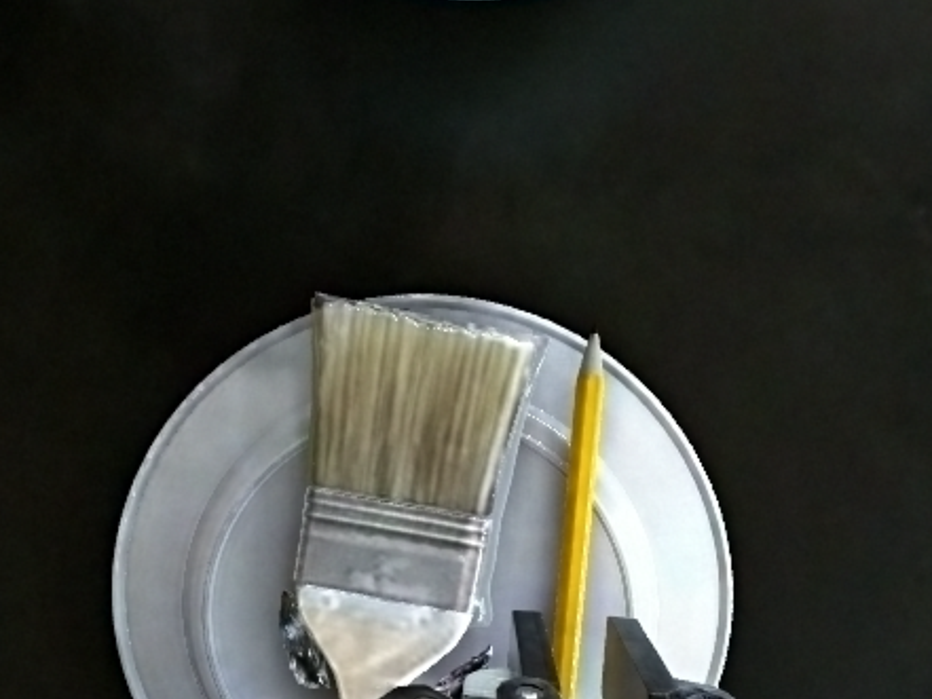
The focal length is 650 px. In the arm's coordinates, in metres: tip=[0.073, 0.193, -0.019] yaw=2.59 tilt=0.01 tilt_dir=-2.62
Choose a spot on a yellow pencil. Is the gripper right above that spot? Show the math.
Yellow pencil: pixel (584, 488)
Spot straight below the gripper: (558, 615)
Gap right in the image ≈ 0.004 m
Gap up in the image ≈ 0.038 m
Image right, in the arm's axes = (cos(yaw), sin(yaw)) = (cos(2.59), sin(2.59)) = (-0.852, 0.524)
Image up, in the arm's axes = (-sin(yaw), cos(yaw)) = (-0.524, -0.852)
Move = gap right × image right + gap up × image up = 0.004 × (-0.852, 0.524) + 0.038 × (-0.524, -0.852) = (-0.023, -0.030) m
Goal = tip + move = (0.073, 0.193) + (-0.023, -0.030) = (0.050, 0.163) m
Length of the move = √((-0.023)² + (-0.030)²) = 0.038 m
Lined up (within 0.02 m)? 0.038 ≥ 0.02, so no
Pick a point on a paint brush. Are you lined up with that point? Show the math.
Paint brush: pixel (381, 379)
Spot straight below the gripper: (558, 615)
Gap right in the image ≈ -0.052 m
Gap up in the image ≈ 0.064 m
Image right, in the arm's axes = (cos(yaw), sin(yaw)) = (cos(2.59), sin(2.59)) = (-0.852, 0.524)
Image up, in the arm's axes = (-sin(yaw), cos(yaw)) = (-0.524, -0.852)
Move = gap right × image right + gap up × image up = -0.052 × (-0.852, 0.524) + 0.064 × (-0.524, -0.852) = (0.011, -0.082) m
Goal = tip + move = (0.073, 0.193) + (0.011, -0.082) = (0.084, 0.111) m
Length of the move = √(0.011² + (-0.082)²) = 0.083 m
Lined up (within 0.02 m)? 0.083 ≥ 0.02, so no
